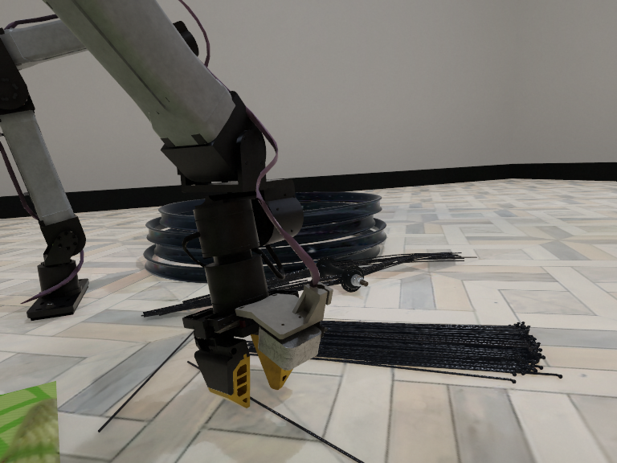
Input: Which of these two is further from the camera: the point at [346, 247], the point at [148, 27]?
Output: the point at [346, 247]
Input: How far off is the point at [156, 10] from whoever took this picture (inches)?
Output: about 12.1 inches
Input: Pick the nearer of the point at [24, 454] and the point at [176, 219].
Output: the point at [24, 454]
